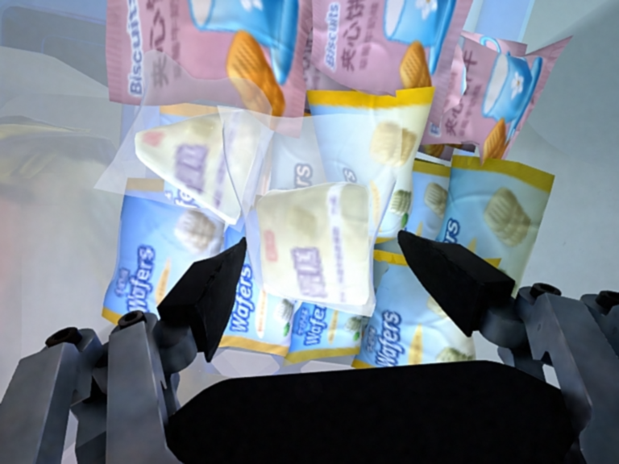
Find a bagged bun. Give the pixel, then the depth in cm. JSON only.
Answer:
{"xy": [180, 167], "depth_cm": 11.9}

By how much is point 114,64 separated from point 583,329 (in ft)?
0.684

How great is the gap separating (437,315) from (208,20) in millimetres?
200

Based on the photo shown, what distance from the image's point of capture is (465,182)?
164 millimetres

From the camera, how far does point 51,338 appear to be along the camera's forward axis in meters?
0.051

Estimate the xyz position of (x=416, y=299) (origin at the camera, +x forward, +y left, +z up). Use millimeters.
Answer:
(151, -71, -45)

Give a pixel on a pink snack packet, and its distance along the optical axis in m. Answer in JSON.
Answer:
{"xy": [495, 116], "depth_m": 0.140}

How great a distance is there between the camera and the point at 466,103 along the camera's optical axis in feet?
0.460

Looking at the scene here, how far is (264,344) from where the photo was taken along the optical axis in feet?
0.596

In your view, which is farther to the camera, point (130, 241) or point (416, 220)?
point (416, 220)

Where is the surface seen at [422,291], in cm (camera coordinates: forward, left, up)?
(15.1, -7.6, -4.0)

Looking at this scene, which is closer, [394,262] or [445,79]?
[445,79]

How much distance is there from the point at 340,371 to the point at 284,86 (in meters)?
0.143

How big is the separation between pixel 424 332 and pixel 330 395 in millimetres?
135

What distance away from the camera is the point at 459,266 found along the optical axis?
7.5cm

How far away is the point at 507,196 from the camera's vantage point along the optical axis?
0.465 feet

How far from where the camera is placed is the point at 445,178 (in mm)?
194

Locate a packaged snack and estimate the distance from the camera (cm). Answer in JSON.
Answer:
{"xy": [334, 180], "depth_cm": 9.7}

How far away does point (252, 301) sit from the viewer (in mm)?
166

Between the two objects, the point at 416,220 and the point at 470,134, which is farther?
the point at 416,220
